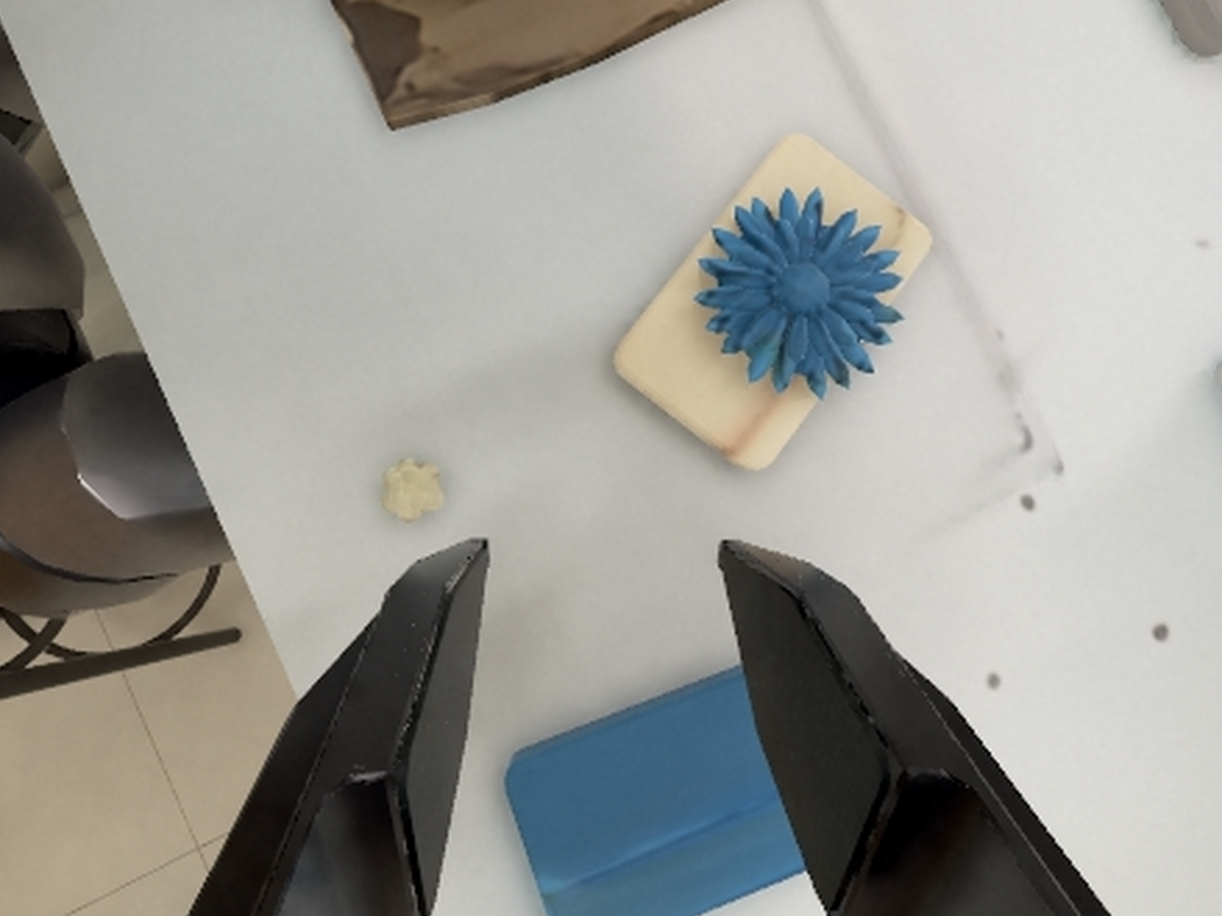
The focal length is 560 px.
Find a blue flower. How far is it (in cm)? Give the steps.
Pixel: (791, 265)
Opposite edges: (749, 379), (845, 211)
Size in pixels = sqrt((845 - 749)^2 + (379 - 211)^2) = 193 px
True size: about 5.5 cm
Depth = focal length * true size / size in pixels = 560 * 5.5 / 193 = 16.0 cm
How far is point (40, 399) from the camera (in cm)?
20.3
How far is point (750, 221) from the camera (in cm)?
15.4
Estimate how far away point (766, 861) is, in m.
0.151
